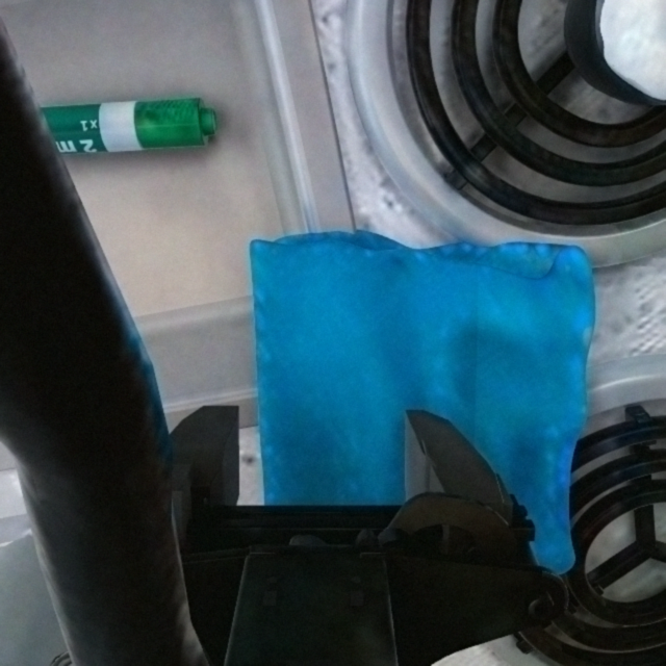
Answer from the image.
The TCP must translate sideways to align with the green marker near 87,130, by 8.5 centimetres left.
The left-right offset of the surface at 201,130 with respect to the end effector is 4.5 centimetres left.
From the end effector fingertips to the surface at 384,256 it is 5.9 centimetres.
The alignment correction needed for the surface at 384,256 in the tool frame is 1.8 centimetres right and 5.4 centimetres up.
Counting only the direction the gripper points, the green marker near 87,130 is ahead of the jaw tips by 7.6 centimetres.
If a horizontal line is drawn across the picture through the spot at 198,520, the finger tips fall above it.
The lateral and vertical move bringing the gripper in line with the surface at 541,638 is 7.4 centimetres right and 7.6 centimetres down.
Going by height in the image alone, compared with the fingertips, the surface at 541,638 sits lower.
